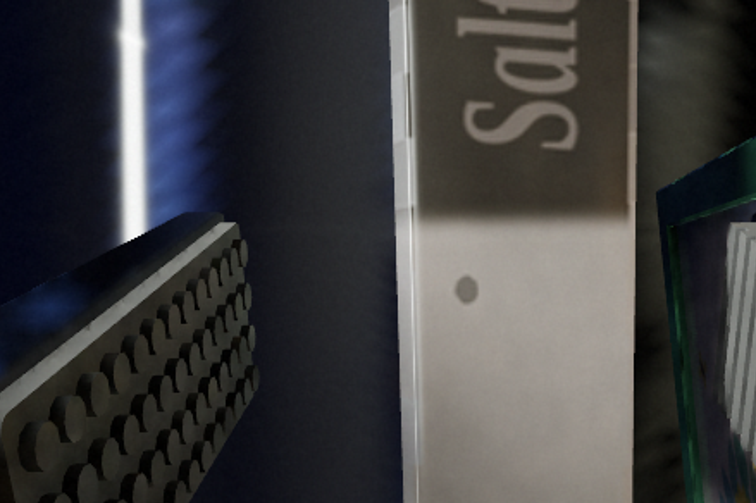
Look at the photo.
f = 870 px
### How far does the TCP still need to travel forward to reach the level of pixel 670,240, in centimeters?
about 14.0 cm

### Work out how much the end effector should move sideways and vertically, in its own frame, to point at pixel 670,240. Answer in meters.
right 0.053 m, then down 0.026 m

